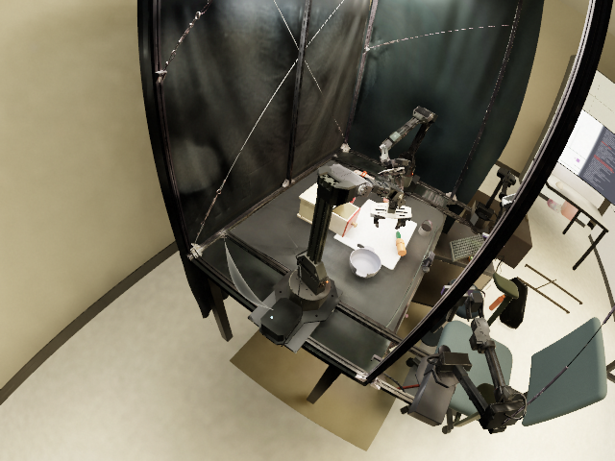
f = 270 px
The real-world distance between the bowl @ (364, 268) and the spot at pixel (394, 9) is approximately 1.33 m.
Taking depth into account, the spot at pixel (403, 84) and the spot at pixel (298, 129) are 0.66 m apart.
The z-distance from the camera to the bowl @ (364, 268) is 0.99 m.
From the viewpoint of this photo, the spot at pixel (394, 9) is 1.02 m away.
